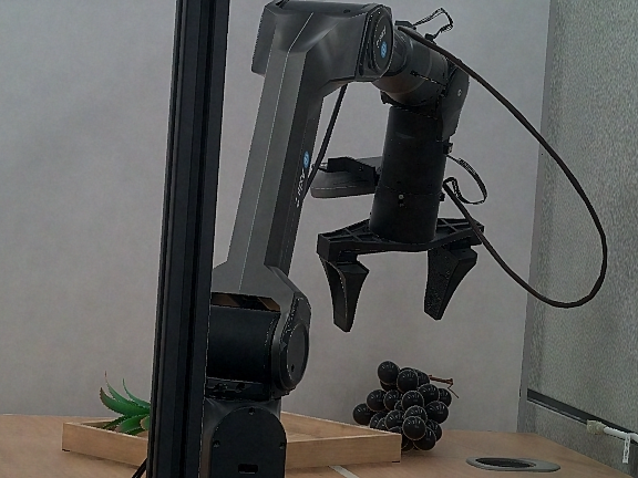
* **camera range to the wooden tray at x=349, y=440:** 2.83m
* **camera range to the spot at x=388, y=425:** 2.96m
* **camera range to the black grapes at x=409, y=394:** 2.95m
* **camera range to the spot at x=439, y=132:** 2.85m
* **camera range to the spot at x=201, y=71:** 2.15m
